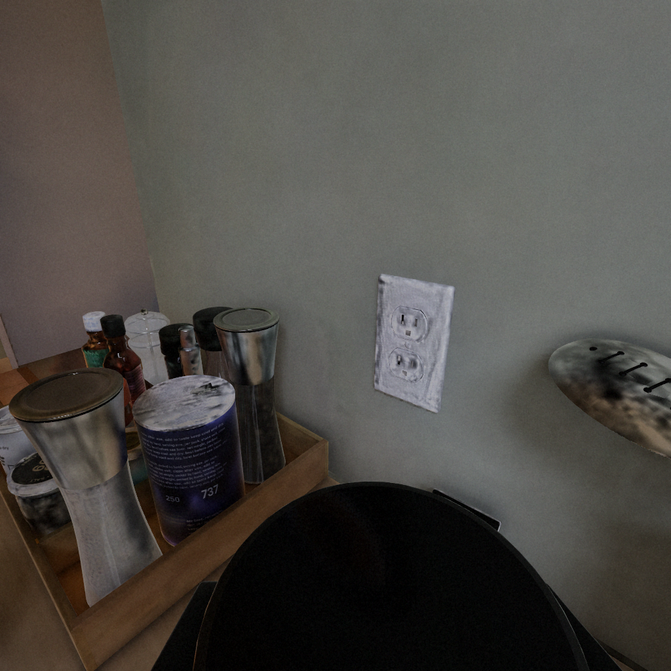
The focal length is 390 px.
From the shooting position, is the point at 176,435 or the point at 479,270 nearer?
the point at 479,270

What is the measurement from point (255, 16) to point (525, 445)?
0.43 metres

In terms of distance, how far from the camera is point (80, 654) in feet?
0.89

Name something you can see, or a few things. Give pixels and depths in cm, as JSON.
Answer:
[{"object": "slotted spoon", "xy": [615, 395], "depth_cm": 19.4}, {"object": "white lidded dark container", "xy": [183, 455], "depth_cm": 31.7}]

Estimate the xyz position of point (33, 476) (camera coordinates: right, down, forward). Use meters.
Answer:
(-0.257, 0.120, 0.329)

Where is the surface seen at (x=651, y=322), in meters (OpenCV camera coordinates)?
(0.183, -0.008, 0.225)

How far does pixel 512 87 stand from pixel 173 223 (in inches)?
17.62

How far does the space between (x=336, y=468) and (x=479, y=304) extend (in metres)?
0.28

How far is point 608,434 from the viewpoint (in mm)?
258

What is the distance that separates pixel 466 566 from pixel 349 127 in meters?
0.33

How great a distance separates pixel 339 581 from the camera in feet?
0.18

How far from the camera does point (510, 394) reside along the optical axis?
294 millimetres

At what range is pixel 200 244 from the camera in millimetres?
508

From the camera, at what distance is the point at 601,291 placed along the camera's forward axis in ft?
0.78

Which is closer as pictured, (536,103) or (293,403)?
(536,103)

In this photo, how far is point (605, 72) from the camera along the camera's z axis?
0.20m

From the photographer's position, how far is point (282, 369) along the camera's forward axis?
475mm
